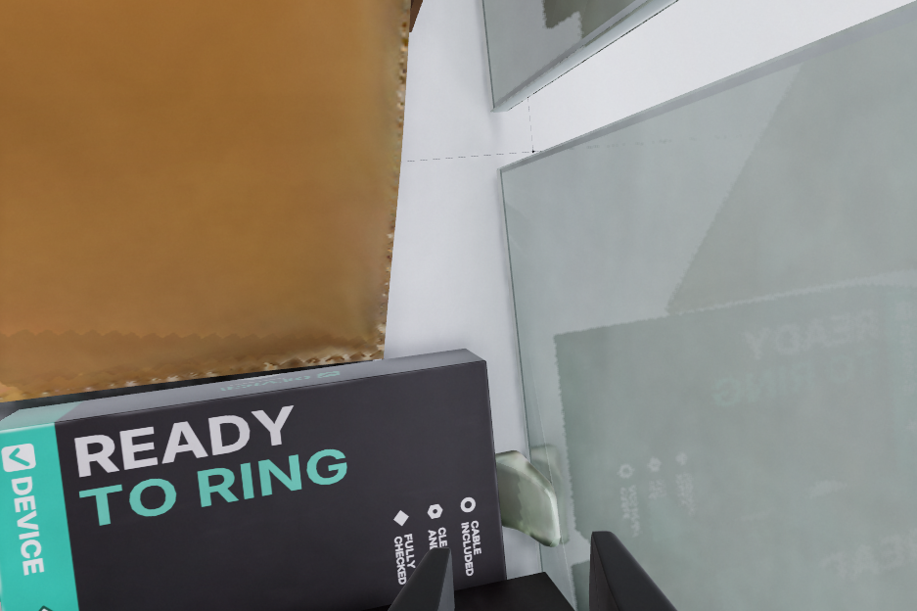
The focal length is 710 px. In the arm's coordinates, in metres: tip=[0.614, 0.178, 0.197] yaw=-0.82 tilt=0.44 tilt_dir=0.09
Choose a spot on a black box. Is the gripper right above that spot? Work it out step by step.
Black box: pixel (197, 495)
Where the gripper would land: (368, 346)
Error right in the picture ≈ -0.073 m
Error up in the picture ≈ -0.051 m
Picture right, in the arm's axes = (cos(yaw), sin(yaw)) = (cos(-0.82), sin(-0.82)) = (0.682, -0.731)
Picture up, in the arm's axes = (-sin(yaw), cos(yaw)) = (0.731, 0.682)
Move = error right · picture right + error up · picture up = -0.073 · (0.682, -0.731) + (-0.051) · (0.731, 0.682) = (-0.087, 0.019) m
Target = tip + move = (0.614, 0.178) + (-0.087, 0.019) = (0.527, 0.197) m
Distance to move = √((-0.087)² + 0.019²) = 0.089 m
Lined up (within 0.02 m)? 0.089 ≥ 0.02, so no
